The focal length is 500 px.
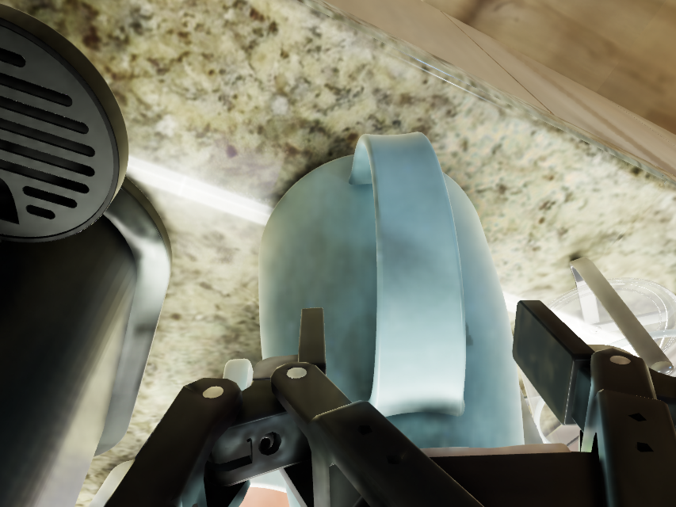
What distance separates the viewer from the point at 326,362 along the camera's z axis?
182 millimetres

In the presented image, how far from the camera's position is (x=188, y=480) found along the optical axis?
0.086 m

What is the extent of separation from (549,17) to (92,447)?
113.5cm

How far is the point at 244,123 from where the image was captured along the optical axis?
25.6cm

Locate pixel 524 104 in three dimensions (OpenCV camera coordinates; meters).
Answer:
(0.098, -0.078, 0.265)

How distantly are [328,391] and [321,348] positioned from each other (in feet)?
0.078

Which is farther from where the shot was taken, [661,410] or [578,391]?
[578,391]

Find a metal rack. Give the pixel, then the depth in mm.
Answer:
[623, 316], 265 mm

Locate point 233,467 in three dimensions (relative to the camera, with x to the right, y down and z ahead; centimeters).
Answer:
(-2.3, 4.8, 11.1)

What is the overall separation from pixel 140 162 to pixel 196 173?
0.030 meters

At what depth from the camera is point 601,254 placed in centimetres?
31.8

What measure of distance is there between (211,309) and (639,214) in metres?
0.272

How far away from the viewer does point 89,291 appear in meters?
0.231

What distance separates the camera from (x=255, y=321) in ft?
1.108

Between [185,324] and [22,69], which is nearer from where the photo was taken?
[22,69]

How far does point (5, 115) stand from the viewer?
0.174 meters

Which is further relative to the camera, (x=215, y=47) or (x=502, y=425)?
(x=215, y=47)

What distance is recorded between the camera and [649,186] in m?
0.290
